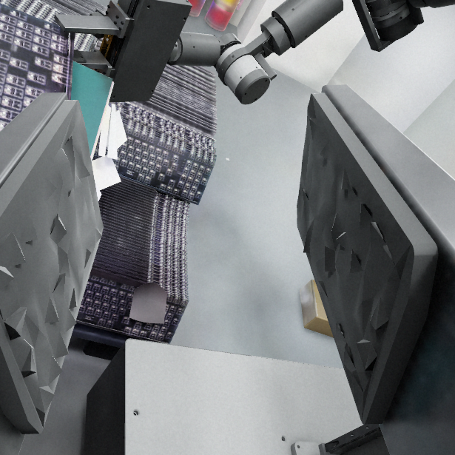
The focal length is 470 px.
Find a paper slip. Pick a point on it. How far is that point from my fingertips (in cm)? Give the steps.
Where the fingertips would meet: pixel (197, 166), depth ≈ 7.9 cm
Paper slip: pixel (146, 299), depth ≈ 102.9 cm
Ahead = object depth - fingertip depth = 102.9 - 7.9 = 95.0 cm
Right of the fingertips ≈ -13.5 cm
Down from the fingertips ≈ 8.2 cm
Straight-line distance = √(ahead² + right² + down²) = √(95.0² + (-13.5)² + 8.2²) = 96.3 cm
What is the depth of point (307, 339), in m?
1.60
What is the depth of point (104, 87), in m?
0.56
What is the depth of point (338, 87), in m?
0.07
